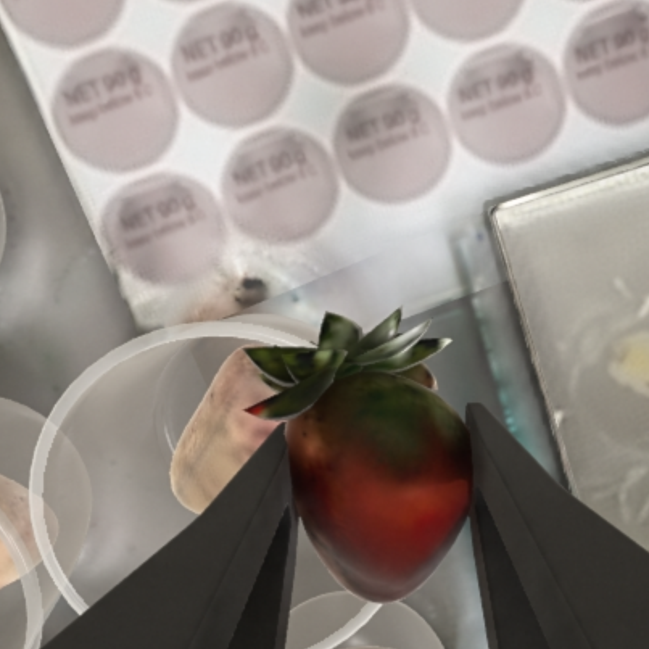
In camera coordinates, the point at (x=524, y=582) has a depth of 7 centimeters.
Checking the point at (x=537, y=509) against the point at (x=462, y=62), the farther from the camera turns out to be the point at (x=462, y=62).
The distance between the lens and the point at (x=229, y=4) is 18 centimeters.
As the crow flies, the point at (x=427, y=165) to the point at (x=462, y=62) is 3 centimeters.
